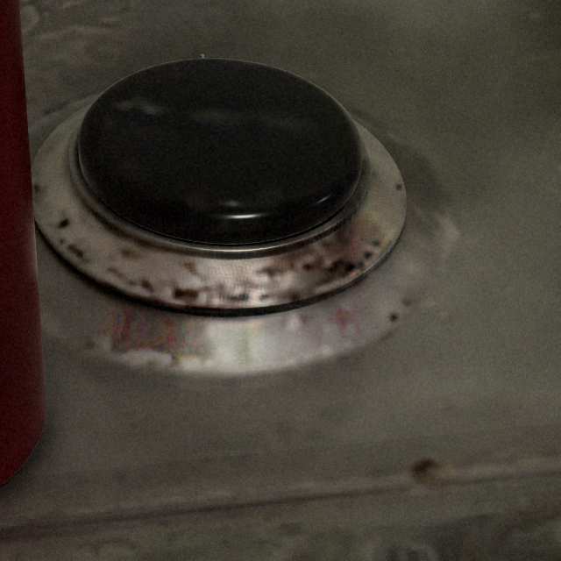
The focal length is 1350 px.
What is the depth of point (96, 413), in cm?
31.7
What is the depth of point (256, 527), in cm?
28.5
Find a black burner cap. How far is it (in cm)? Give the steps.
Position in the image: (207, 185)
Opposite edges: (78, 141), (361, 161)
Span in the image = sqrt((361 - 78)^2 + (161 - 141)^2) = 284 px
Physical span ≈ 7.4 cm
Depth = focal length * physical span / span in the image = 1350 * 7.4 / 284 = 35.2 cm
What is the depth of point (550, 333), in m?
0.349
